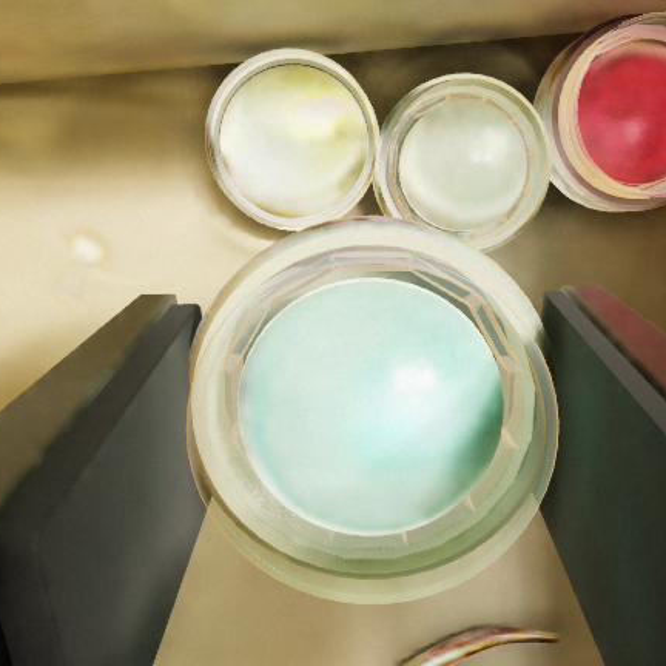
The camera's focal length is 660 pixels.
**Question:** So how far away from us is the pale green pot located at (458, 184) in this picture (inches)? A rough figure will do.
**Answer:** 5 in

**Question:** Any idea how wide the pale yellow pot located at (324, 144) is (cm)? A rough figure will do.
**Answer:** 4 cm

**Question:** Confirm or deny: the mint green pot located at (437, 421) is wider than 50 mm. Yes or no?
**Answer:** no

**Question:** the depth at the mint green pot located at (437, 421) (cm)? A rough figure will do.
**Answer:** 6 cm

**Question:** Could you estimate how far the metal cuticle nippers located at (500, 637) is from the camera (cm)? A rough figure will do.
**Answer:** 17 cm

